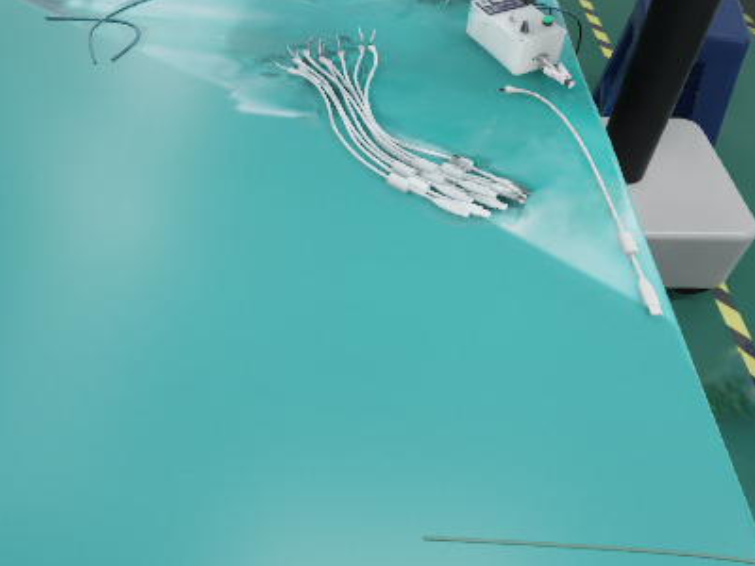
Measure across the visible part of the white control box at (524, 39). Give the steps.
Actual span ≈ 10.9 cm
Edge pixels: (504, 65), (544, 15)
Span in the image = √((544 - 504)² + (65 - 15)²) = 64 px
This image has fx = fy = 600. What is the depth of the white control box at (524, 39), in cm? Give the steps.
Distance from the camera = focal length · actual span / span in the image = 600 · 10.9 / 64 = 102.2 cm
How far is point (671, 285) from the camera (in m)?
1.532
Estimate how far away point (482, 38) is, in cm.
103.9
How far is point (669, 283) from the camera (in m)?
1.527
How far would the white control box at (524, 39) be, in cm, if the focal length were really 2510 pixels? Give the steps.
Distance from the camera = focal length · actual span / span in the image = 2510 · 10.9 / 64 = 427.5 cm
